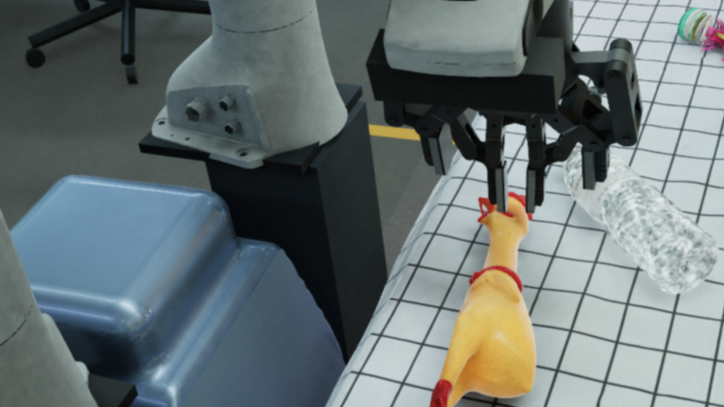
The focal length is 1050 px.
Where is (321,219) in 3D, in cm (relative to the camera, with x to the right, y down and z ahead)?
(-4.4, 1.7, 115.8)

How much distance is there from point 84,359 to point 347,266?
37.5cm

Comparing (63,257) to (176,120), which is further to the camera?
(176,120)

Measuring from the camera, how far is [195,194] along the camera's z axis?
3.428 ft

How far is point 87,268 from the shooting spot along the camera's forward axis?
0.965 meters

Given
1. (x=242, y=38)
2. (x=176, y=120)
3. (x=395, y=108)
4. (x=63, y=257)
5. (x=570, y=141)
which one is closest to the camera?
(x=395, y=108)

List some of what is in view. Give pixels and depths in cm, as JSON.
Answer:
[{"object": "clear plastic bottle", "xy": [617, 201], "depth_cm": 92.2}, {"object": "orange rubber chicken", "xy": [503, 320], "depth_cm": 79.1}]

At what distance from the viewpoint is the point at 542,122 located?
81.8cm

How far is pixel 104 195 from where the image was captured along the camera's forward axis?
3.484 ft

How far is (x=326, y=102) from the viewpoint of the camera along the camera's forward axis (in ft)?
3.732

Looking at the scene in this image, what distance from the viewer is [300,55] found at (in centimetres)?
109.2

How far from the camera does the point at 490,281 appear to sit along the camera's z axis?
830 millimetres

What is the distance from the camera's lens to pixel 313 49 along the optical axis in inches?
43.52

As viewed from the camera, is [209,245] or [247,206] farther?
[247,206]

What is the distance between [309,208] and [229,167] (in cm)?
10.0

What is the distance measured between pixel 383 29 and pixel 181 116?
687 mm

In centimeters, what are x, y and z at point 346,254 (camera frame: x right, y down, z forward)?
(-1.8, 6.0, 122.9)

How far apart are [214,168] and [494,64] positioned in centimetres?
74.1
